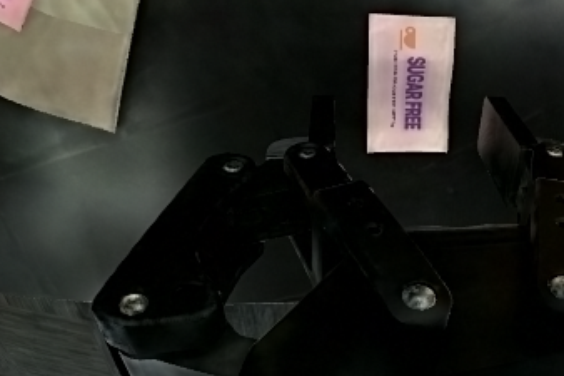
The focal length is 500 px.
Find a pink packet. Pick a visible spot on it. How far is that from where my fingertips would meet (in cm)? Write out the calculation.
Where the fingertips would meet: at (406, 117), depth ≈ 17.3 cm
Pink packet: at (424, 62), depth ≈ 19.8 cm
Forward = object depth − fingertip depth = 19.8 − 17.3 = 2.5 cm
Right of the fingertips ≈ 1.1 cm
Down from the fingertips ≈ -2.3 cm
Total distance = √(forward² + right² + down²) = √(2.5² + 1.1² + (-2.3)²) = 3.6 cm
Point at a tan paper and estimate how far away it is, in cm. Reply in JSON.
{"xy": [74, 52], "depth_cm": 19.4}
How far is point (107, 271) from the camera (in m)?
0.261
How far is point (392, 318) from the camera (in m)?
0.074
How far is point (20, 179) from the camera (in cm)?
23.3
